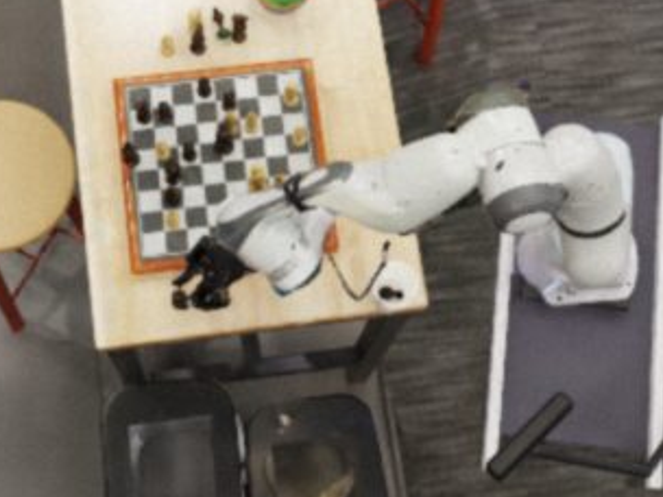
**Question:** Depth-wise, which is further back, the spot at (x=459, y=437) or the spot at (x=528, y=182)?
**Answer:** the spot at (x=459, y=437)

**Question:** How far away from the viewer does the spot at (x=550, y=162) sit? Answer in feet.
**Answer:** approximately 6.3 ft

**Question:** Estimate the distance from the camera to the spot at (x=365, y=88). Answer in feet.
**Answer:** approximately 8.1 ft

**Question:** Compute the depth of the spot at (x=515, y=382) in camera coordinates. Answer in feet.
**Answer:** approximately 8.2 ft

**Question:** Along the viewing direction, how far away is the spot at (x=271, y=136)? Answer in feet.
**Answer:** approximately 8.0 ft

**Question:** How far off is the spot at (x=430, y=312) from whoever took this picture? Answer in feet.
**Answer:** approximately 11.2 ft

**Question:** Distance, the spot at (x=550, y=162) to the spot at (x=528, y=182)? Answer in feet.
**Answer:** approximately 0.2 ft

